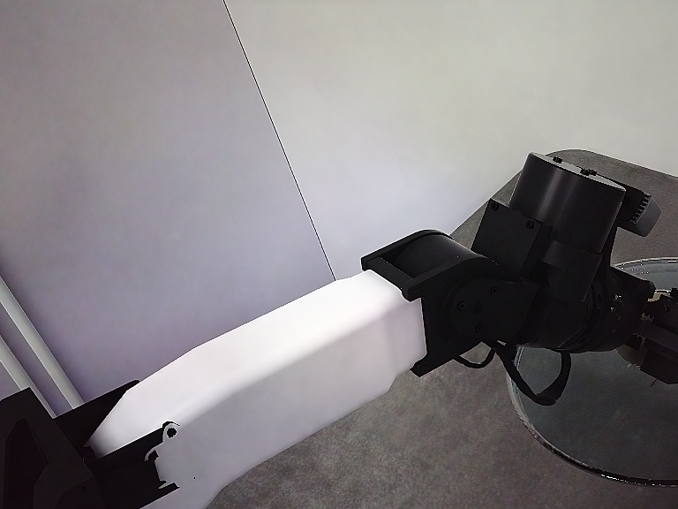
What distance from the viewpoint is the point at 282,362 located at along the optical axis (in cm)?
53.5

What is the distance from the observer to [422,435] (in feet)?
3.44

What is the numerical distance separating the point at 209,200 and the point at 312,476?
2.945ft

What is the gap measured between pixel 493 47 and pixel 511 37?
40 millimetres

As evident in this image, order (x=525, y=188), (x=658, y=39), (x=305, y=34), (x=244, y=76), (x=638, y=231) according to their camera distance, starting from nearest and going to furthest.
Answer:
(x=525, y=188) → (x=638, y=231) → (x=658, y=39) → (x=305, y=34) → (x=244, y=76)

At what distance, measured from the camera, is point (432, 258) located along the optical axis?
58.9 cm

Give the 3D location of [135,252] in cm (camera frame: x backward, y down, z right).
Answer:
(-179.6, -0.4, -34.1)

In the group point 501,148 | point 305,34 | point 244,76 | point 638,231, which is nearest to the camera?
point 638,231

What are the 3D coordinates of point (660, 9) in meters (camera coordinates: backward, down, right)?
(-1.096, -0.255, 0.334)

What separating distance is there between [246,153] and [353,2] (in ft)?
1.55

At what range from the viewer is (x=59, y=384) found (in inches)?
69.13

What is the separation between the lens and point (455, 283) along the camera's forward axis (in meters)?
0.58

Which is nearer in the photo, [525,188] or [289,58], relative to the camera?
[525,188]

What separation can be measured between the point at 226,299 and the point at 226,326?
0.06 metres

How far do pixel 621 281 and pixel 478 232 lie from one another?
0.379 ft

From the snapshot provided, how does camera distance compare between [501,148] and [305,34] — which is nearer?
[501,148]

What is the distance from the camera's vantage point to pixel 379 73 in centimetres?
155.8

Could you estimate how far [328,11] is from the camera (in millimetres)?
1551

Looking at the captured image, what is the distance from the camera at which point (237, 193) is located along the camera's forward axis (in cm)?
190.3

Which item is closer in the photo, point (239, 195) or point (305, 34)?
point (305, 34)

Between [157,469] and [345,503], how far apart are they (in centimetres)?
52.3

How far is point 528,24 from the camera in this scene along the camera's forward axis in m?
1.26

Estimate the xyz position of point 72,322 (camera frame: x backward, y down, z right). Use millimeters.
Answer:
(-1757, 112, -436)
